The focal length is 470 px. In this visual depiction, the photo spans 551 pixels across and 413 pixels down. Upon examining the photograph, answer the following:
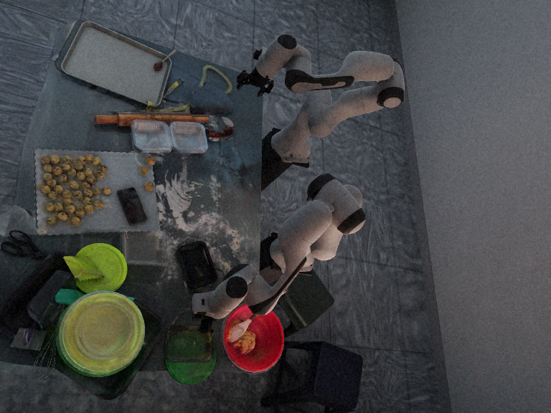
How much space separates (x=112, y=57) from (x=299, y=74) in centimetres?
89.9

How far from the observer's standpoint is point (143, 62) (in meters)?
2.132

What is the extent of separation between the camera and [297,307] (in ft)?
7.828

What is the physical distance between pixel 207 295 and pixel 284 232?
1.103ft

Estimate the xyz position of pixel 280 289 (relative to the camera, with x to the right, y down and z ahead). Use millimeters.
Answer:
(15, 263, 1492)

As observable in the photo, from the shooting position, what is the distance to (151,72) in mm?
2134

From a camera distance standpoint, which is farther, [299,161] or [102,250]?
[299,161]

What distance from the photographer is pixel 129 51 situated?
6.951ft

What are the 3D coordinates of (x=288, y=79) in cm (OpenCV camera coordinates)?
(4.6, -46.5, 172.3)

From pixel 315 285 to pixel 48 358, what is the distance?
4.468 ft

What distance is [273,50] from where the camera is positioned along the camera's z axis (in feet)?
5.575

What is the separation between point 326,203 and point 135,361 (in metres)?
0.859

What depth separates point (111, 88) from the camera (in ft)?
6.579

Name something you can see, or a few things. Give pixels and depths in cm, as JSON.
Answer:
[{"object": "black phone", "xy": [137, 209], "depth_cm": 184.8}, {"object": "black scissors", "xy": [38, 252], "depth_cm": 162.5}, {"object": "dark stool", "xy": [330, 386], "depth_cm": 231.9}, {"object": "translucent rectangular dish", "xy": [184, 342], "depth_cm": 174.2}, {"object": "light grey scalloped sheet", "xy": [125, 178], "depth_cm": 188.4}, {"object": "black plastic tray", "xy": [198, 252], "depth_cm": 191.7}]

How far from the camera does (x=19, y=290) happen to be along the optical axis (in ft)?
5.018

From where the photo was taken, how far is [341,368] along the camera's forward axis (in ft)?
7.835

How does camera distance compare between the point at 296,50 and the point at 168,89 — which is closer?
the point at 296,50

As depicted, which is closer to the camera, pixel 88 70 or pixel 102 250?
pixel 102 250
